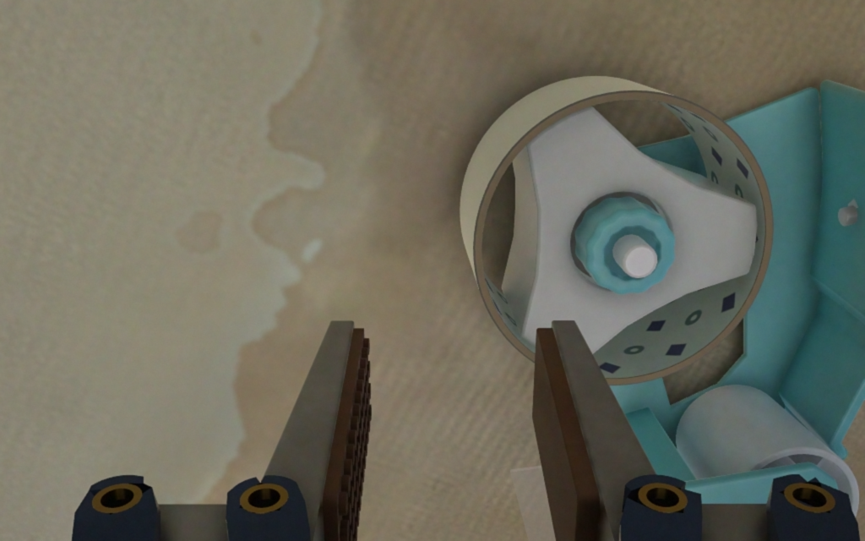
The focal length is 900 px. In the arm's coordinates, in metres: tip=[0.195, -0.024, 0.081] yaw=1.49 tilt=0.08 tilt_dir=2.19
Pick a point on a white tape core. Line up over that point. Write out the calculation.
White tape core: pixel (665, 332)
Spot straight below the gripper: (421, 208)
Gap right in the image ~ 0.071 m
Gap up in the image ~ -0.030 m
Image right, in the arm's axes = (cos(yaw), sin(yaw)) = (cos(1.49), sin(1.49)) = (0.081, 0.997)
Image up, in the arm's axes = (-sin(yaw), cos(yaw)) = (-0.997, 0.081)
Move = gap right * image right + gap up * image up = 0.071 * (0.081, 0.997) + (-0.030) * (-0.997, 0.081) = (0.036, 0.068) m
New position = tip + move = (0.195, -0.024) + (0.036, 0.068) = (0.231, 0.044) m
Distance to move = sqrt(0.036**2 + 0.068**2) = 0.077 m
Lined up already (within 0.02 m)? 0.077 >= 0.02, so no
